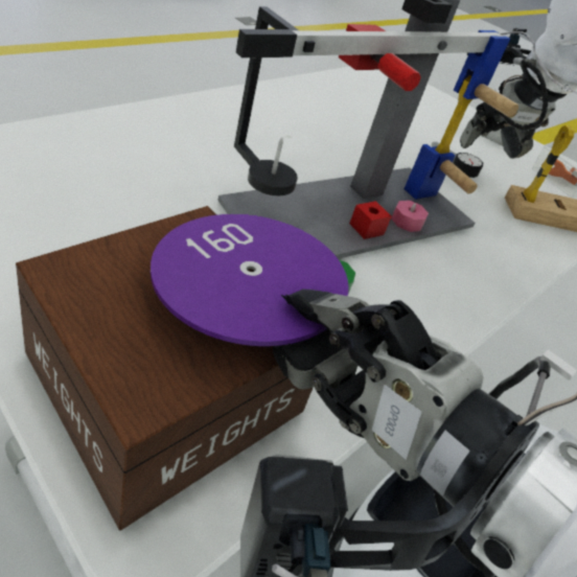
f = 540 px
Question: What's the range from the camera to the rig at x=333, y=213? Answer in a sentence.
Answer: The rig at x=333, y=213 sits 68.6 centimeters from the camera.

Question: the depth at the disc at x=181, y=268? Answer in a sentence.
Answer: The camera sees the disc at x=181, y=268 at a depth of 36.9 centimeters.

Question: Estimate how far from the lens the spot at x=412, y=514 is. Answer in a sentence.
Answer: Relative to the camera, the spot at x=412, y=514 sits at a depth of 95.0 centimeters.

